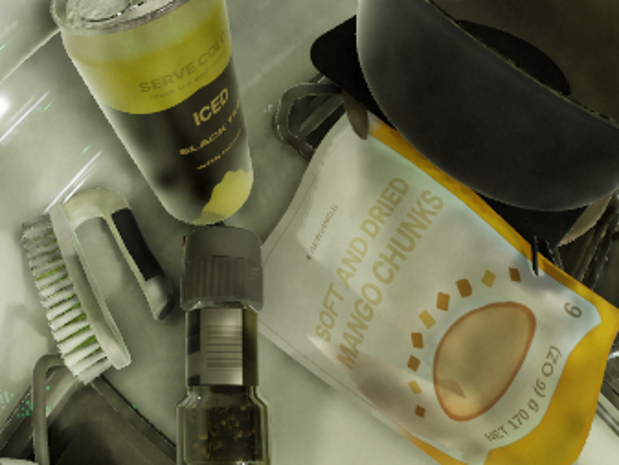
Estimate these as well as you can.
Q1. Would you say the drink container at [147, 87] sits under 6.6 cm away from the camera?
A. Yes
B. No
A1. B

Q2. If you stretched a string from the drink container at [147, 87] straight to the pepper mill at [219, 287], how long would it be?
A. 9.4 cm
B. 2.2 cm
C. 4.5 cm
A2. A

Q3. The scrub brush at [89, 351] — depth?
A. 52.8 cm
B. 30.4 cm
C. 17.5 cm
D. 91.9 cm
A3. C

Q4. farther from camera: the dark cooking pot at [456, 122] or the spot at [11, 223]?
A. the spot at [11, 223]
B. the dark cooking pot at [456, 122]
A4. A

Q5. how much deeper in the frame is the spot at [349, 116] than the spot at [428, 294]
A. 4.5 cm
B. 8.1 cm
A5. A

